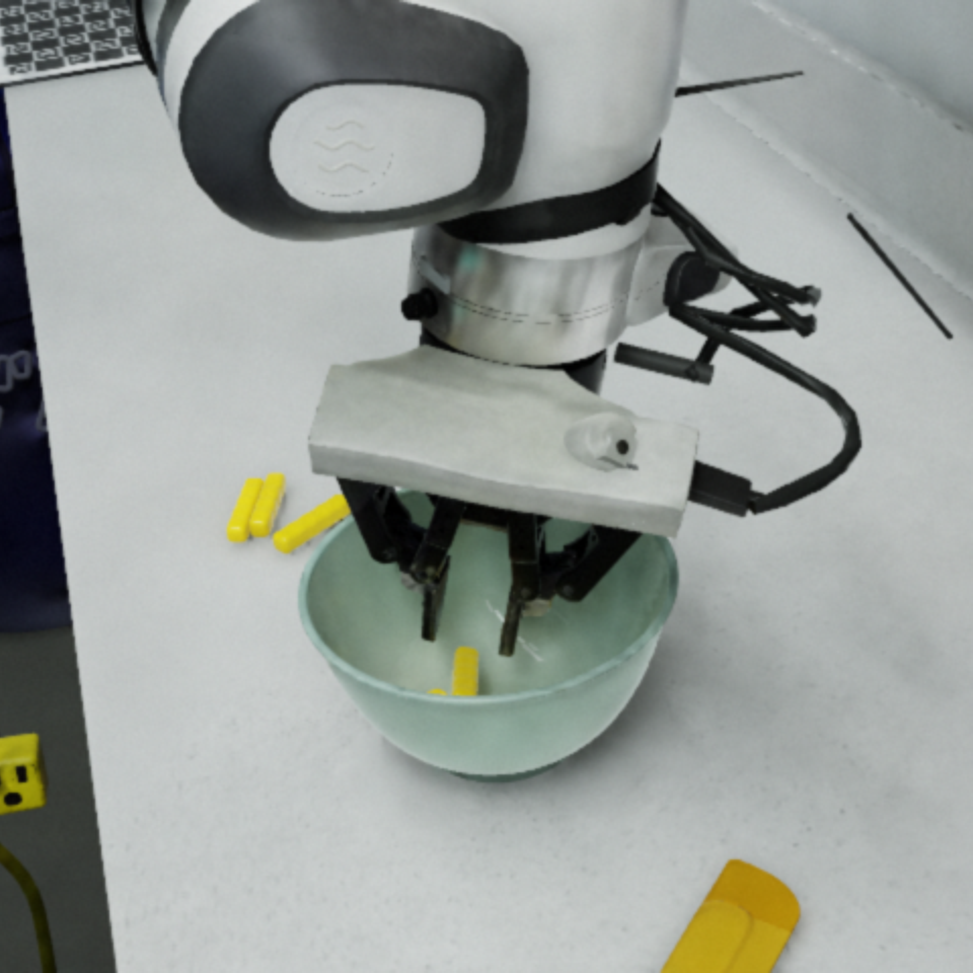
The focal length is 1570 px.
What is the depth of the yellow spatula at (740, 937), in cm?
61.8
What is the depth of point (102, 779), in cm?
72.7
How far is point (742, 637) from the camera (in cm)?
77.5
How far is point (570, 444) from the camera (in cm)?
53.8
